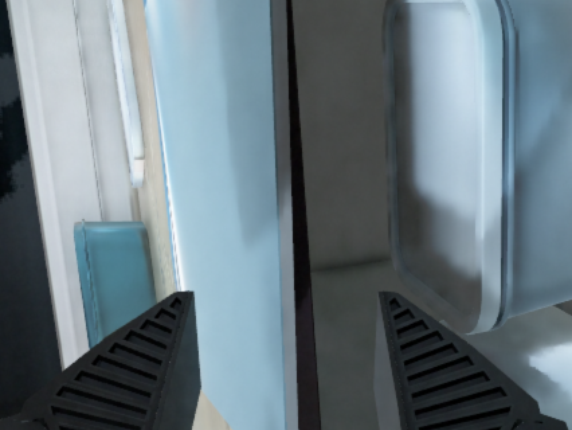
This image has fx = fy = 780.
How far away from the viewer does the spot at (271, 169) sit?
16.2 cm
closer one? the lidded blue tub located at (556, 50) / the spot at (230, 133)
The spot at (230, 133)
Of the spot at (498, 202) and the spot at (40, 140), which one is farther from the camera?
The spot at (40, 140)
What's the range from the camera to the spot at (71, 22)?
76.0 cm
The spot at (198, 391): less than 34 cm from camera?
Yes
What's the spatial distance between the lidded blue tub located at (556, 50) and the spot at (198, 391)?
17.9 cm
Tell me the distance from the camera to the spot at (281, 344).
17.4 cm
